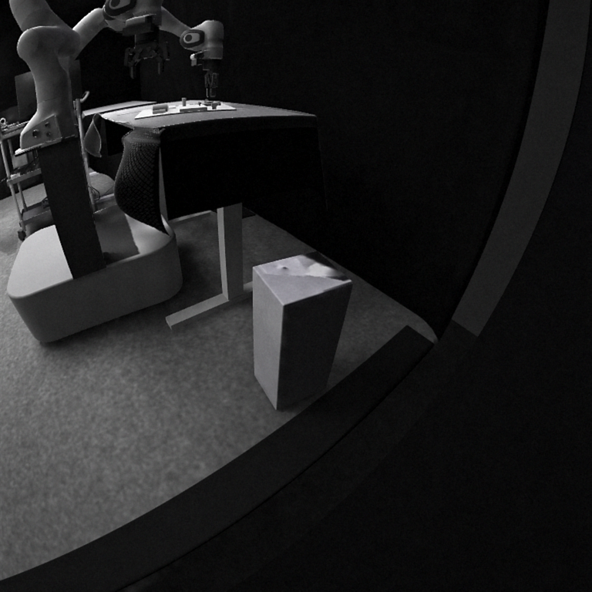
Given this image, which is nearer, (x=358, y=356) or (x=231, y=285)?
(x=358, y=356)

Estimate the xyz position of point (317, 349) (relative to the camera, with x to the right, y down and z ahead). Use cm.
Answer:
(6.0, 15.1, 85.6)

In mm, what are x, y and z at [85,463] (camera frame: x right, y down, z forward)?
(-659, 526, 706)

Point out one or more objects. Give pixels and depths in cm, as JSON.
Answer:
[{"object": "tall rectangular box", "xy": [308, 314], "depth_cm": 73.5}, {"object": "white board", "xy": [202, 108], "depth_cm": 94.4}, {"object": "cart", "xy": [42, 208], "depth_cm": 184.4}]

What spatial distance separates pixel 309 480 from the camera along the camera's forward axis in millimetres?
783

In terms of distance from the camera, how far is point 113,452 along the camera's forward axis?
2.497 feet

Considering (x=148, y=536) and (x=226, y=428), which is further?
(x=226, y=428)

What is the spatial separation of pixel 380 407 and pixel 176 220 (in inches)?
65.39

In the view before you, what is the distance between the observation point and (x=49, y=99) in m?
0.564

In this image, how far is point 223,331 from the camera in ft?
4.008

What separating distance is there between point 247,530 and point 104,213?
1.564 metres

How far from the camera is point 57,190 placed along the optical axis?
731 mm

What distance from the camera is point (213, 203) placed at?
2.905 ft

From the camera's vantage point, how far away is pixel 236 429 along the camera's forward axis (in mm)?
895

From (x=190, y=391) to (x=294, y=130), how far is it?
3.146 feet

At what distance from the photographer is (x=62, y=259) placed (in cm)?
102.5

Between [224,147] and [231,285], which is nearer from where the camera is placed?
[224,147]

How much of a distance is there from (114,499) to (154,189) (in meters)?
0.873
